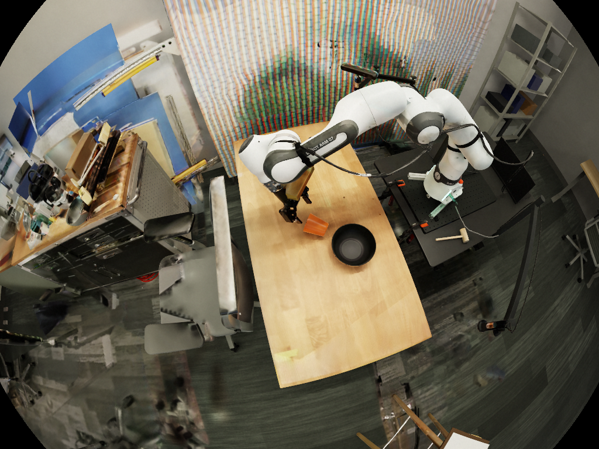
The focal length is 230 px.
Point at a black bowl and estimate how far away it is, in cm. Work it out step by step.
Location: (355, 237)
Edges: (331, 244), (376, 244)
Size in pixels = 376 - 331 = 45 px
Physical size ≈ 17.0 cm
Distance = focal length × physical size / size in pixels = 230 × 17.0 / 45 = 86.9 cm
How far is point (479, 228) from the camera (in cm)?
93.2
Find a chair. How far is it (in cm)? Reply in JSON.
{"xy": [190, 303], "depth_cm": 107.6}
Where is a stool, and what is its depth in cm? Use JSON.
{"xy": [437, 442], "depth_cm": 57.1}
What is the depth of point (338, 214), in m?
0.98
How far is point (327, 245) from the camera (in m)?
0.92
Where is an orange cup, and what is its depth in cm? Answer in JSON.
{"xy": [316, 228], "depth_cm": 89.2}
